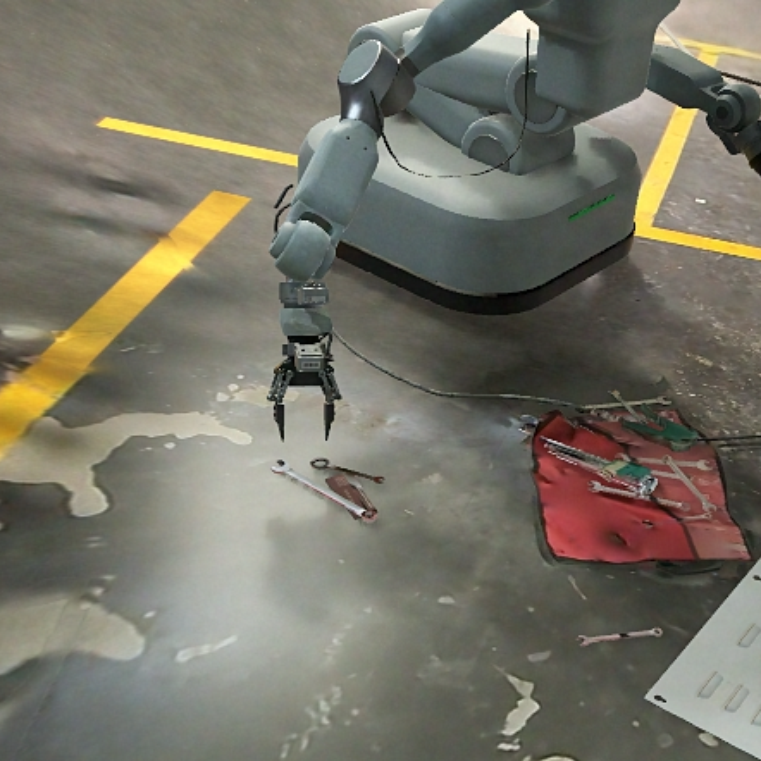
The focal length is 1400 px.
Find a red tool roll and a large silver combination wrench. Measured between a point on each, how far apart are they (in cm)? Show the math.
Red tool roll: pixel (581, 534), depth ≈ 219.8 cm
Large silver combination wrench: pixel (286, 465), depth ≈ 228.3 cm
Difference in the image plane ≈ 48.4 cm
Depth difference = 228.3 - 219.8 = 8.5 cm
Distance = sqrt(difference in the image plane^2 + depth difference^2) = sqrt(48.4^2 + 8.5^2) = 49.1 cm
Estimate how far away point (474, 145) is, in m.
2.72
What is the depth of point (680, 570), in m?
2.14
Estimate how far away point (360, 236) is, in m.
2.74
